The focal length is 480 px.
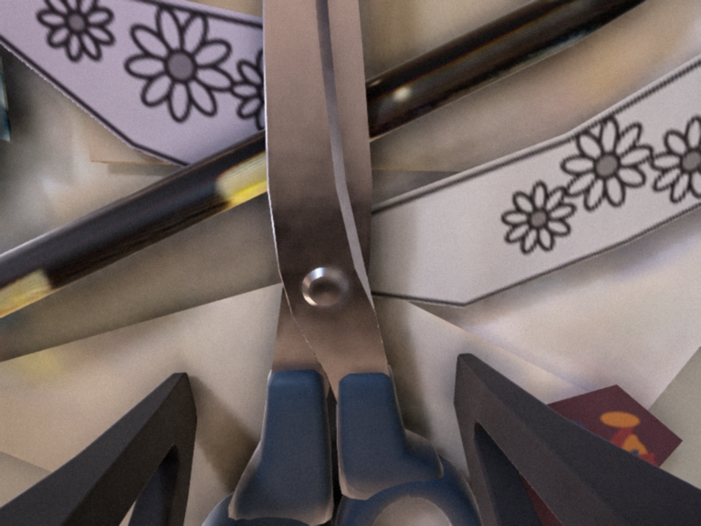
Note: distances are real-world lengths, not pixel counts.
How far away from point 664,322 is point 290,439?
91mm

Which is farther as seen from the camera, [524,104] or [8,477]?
[8,477]

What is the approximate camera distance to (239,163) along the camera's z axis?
79 mm

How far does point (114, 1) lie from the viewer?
77 mm

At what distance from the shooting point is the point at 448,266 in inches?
3.88

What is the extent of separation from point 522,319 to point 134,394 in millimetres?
89

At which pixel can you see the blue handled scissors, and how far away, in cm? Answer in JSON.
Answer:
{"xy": [313, 315], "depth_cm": 8.8}

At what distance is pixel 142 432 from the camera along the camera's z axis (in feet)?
0.26

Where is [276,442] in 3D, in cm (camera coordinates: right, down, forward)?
(-1.5, 3.6, 9.7)

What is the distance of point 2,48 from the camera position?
8.4 centimetres

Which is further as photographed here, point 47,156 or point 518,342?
point 518,342

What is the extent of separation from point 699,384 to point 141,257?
140 mm

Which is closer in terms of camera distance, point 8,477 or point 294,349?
point 294,349

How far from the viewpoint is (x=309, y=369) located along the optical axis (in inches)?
3.76

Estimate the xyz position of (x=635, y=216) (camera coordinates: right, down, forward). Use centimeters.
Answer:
(5.7, -0.9, 9.7)

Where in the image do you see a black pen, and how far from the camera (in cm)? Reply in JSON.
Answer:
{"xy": [199, 204], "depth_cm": 7.9}

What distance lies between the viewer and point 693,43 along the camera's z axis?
87 millimetres

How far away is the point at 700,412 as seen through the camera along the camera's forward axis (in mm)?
129

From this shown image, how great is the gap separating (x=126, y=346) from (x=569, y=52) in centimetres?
10.4
